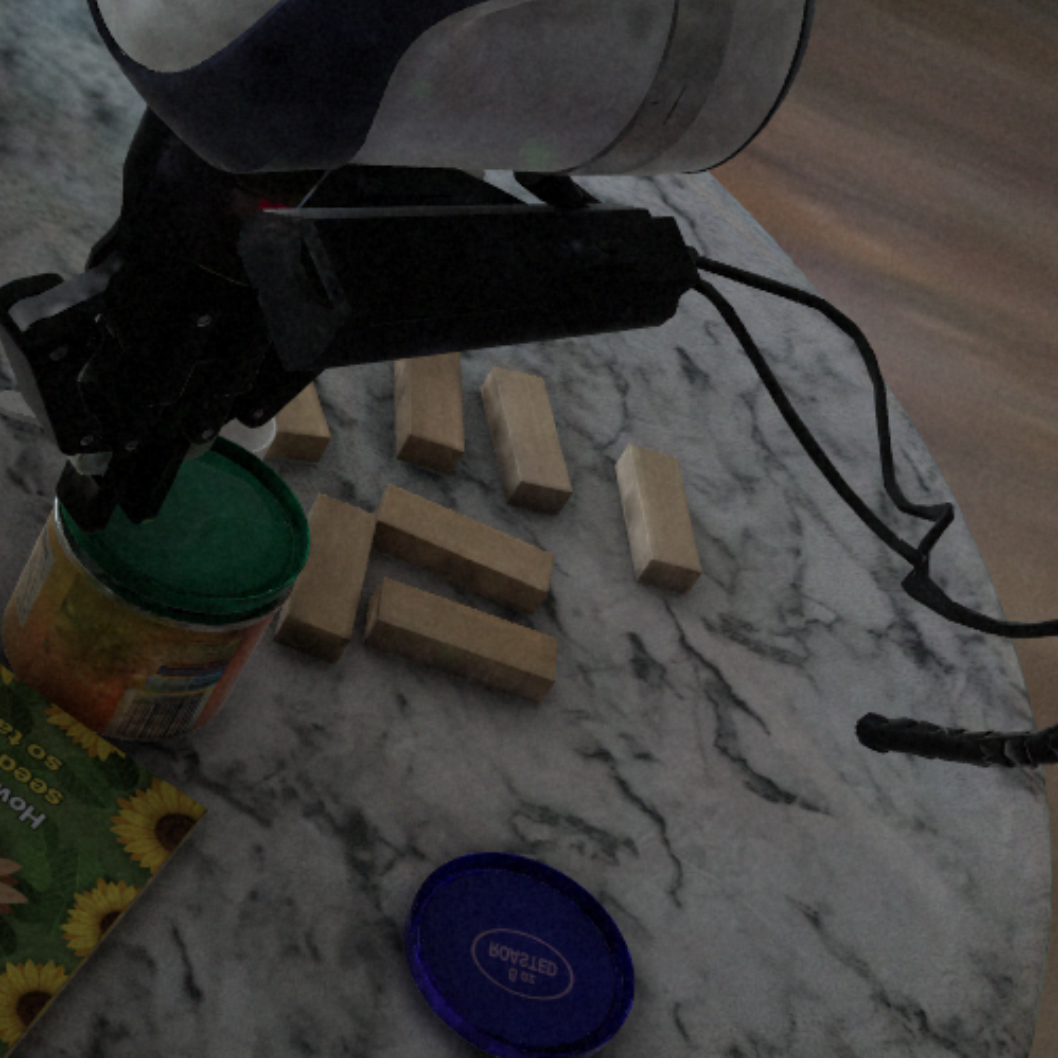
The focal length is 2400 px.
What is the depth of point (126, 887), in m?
0.777
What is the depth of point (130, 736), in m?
0.831
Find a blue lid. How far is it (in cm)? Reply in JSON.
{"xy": [480, 921], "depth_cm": 85.1}
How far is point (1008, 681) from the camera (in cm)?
113.6
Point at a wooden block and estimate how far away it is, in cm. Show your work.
Pixel: (429, 628)
Edge pixels: (368, 608), (555, 675)
Size in pixels = √((555 - 368)² + (675 - 608)²) = 199 px
True size ≈ 7.7 cm
Distance = focal length × true size / size in pixels = 2400 × 7.7 / 199 = 92.9 cm
